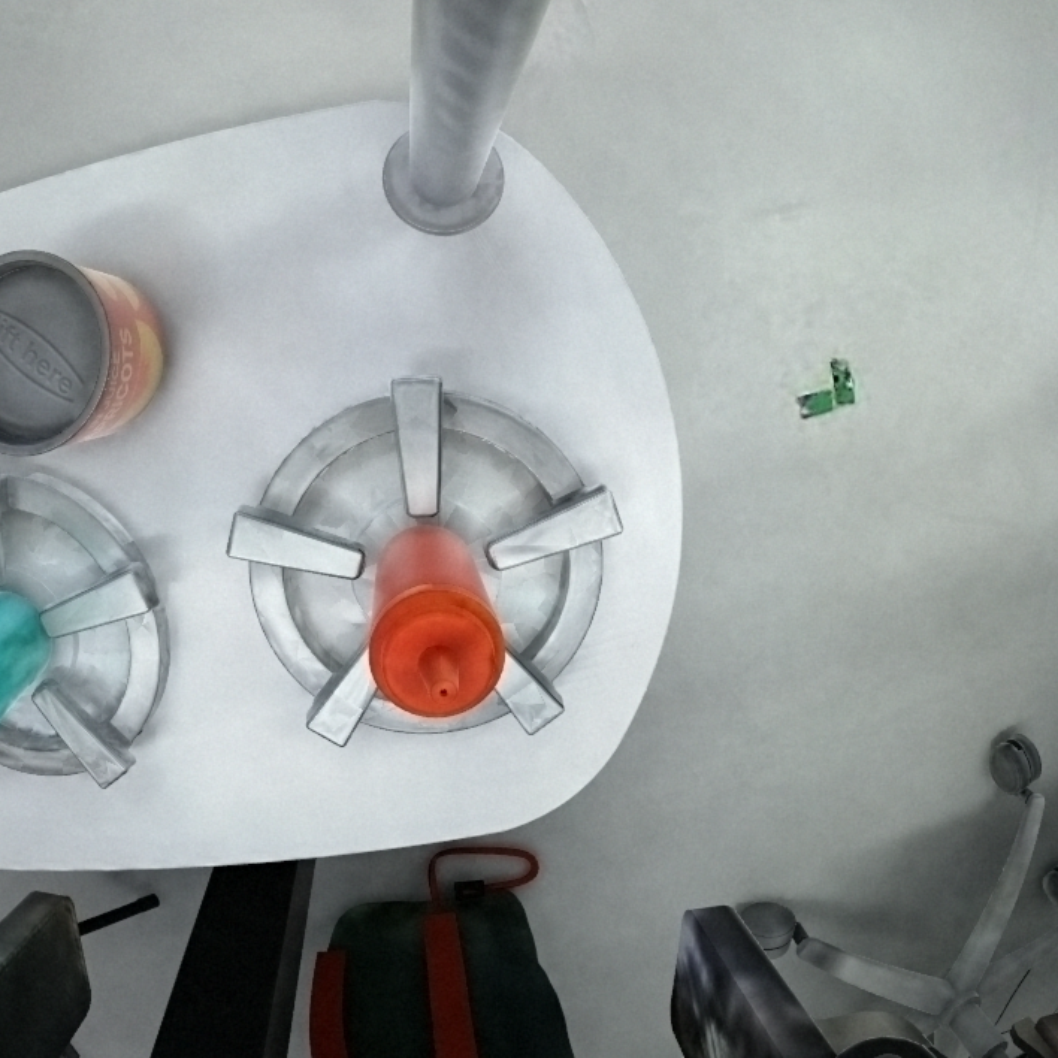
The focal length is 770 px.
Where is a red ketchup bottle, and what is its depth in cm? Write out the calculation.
Location: (428, 553)
Opposite edges: (375, 584), (476, 567)
Size in pixels = sqrt((476 - 375)^2 + (584 - 567)^2) = 102 px
Real size ≈ 3.2 cm
Depth = focal length * real size / size in pixels = 770 * 3.2 / 102 = 24.2 cm
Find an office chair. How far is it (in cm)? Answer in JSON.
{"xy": [937, 1001], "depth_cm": 71.2}
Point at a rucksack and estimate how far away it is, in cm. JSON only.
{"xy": [384, 972], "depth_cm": 67.3}
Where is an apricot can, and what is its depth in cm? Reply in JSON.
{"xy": [117, 295], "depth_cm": 23.9}
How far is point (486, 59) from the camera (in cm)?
12.8
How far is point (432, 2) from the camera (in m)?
0.112
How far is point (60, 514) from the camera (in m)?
0.273
